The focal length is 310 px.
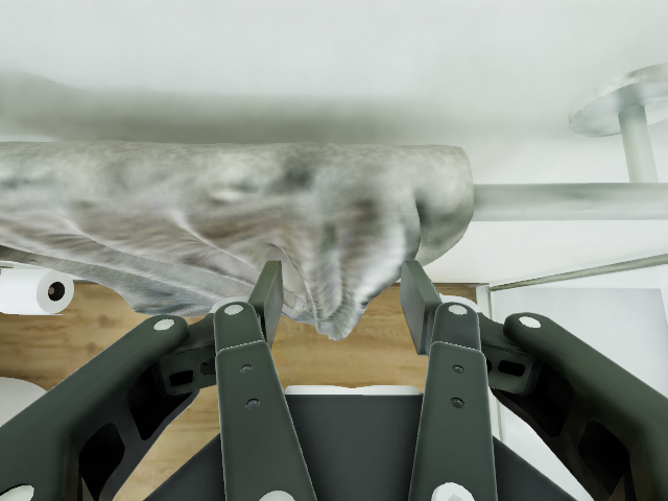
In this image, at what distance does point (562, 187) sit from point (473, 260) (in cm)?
56.6

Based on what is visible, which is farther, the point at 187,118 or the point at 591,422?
the point at 187,118

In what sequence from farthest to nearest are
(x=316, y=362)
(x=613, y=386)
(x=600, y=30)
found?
1. (x=316, y=362)
2. (x=600, y=30)
3. (x=613, y=386)

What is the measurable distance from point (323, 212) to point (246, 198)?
0.034 meters

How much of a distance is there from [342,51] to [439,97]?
6.2 cm

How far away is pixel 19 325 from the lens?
1224 millimetres

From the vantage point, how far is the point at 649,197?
15.2 centimetres

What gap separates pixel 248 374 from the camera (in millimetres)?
65

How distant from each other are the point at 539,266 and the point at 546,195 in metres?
0.732

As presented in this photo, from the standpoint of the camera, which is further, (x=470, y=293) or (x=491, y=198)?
(x=470, y=293)

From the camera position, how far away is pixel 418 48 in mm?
141

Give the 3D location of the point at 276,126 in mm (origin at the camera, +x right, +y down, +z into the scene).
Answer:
(-37, -79, 201)

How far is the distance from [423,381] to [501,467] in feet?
4.160

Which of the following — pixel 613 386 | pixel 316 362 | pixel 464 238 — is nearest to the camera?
pixel 613 386

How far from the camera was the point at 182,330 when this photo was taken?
8.7 cm

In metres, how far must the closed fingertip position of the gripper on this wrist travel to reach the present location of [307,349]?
1.138

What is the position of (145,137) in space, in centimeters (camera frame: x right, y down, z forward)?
(-12.8, -7.7, 21.4)

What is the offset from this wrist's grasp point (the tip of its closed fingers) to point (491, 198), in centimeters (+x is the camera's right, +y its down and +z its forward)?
(7.1, -3.7, 0.8)

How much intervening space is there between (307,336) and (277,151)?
3.777 ft

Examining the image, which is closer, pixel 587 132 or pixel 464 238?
pixel 587 132

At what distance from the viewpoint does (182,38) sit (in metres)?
0.137

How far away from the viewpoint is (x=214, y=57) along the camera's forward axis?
0.147 meters

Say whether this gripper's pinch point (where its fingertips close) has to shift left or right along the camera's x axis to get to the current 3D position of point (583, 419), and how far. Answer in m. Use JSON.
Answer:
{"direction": "right", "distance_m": 0.053}

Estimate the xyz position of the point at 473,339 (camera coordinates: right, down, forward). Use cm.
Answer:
(3.6, 2.3, 8.1)

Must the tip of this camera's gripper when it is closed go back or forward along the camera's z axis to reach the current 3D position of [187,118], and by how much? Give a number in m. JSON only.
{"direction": "forward", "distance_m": 0.050}

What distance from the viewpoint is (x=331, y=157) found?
138 mm

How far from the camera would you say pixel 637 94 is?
0.525 ft
